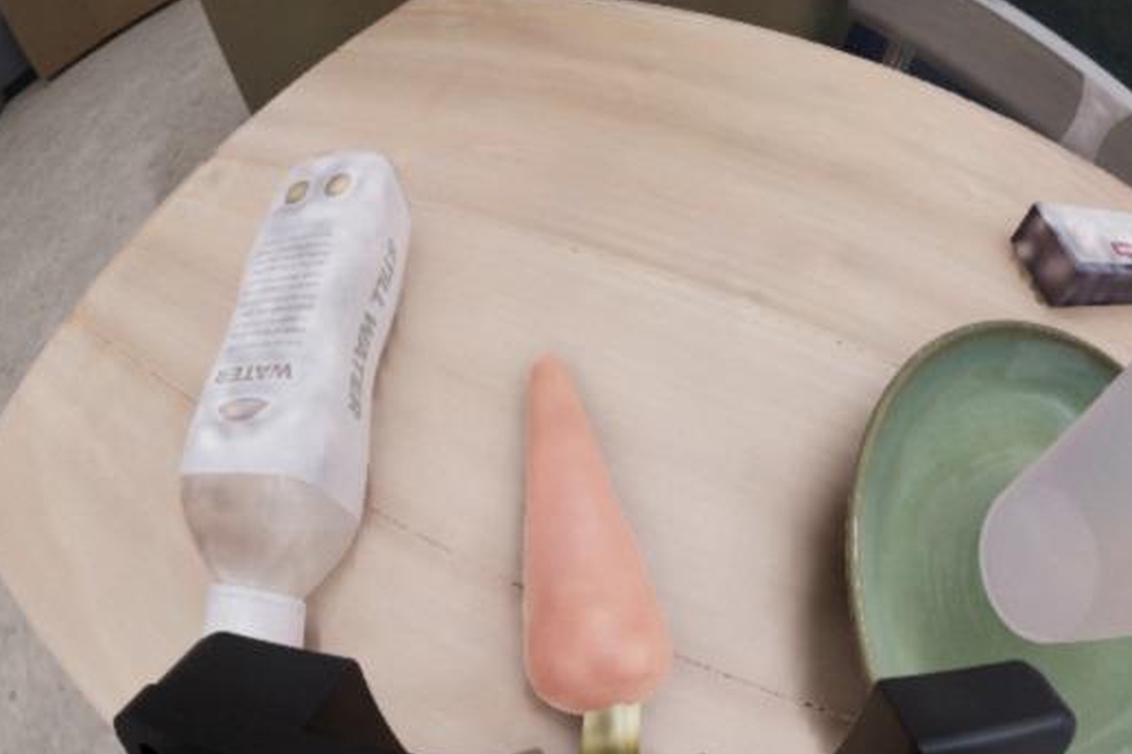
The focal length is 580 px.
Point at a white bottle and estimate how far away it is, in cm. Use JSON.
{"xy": [315, 379], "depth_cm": 17.3}
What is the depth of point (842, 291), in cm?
24.8
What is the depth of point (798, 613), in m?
0.18
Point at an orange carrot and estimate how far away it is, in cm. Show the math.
Location: (580, 540)
Edge pixels: (524, 568), (641, 562)
Size in the image = √((641 − 524)² + (568 − 562)²) = 117 px
Actual size ≈ 3.5 cm
Distance = focal length × actual size ÷ size in the image = 580 × 3.5 ÷ 117 = 17.4 cm
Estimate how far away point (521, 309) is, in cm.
24.8
